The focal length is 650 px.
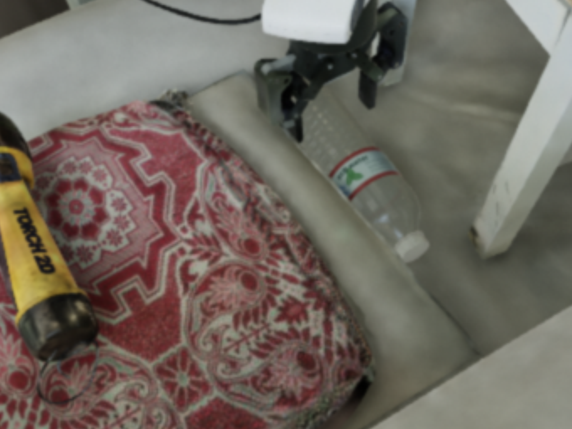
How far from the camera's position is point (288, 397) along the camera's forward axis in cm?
45.4

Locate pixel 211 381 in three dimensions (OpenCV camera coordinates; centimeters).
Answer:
(-5.3, 11.8, 45.7)

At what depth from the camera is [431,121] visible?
2.367ft

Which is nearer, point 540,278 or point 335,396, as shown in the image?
point 335,396

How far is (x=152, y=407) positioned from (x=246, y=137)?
0.877 feet

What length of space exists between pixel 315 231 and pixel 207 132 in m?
0.13

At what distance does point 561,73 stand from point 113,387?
0.37 meters

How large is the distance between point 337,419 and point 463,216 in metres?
0.27

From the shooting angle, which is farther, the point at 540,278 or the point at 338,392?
the point at 540,278

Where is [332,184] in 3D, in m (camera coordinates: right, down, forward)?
(0.042, -0.027, 0.601)

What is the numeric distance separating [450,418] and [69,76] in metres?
0.56

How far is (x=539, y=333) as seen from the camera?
297 millimetres

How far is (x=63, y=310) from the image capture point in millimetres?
418

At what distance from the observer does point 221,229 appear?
51.4 cm

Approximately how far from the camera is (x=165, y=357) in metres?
0.47

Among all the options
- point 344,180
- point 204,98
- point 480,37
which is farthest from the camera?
point 480,37

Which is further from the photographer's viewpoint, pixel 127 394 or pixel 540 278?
pixel 540 278

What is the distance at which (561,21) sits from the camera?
1.363 feet

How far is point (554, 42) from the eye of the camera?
43.1 centimetres

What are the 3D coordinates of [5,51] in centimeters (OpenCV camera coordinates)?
(-30.8, -17.9, 71.5)

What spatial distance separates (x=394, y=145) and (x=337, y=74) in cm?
14.3

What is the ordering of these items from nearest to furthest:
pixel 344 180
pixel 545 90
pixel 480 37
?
pixel 545 90, pixel 344 180, pixel 480 37

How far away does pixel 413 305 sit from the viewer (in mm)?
528
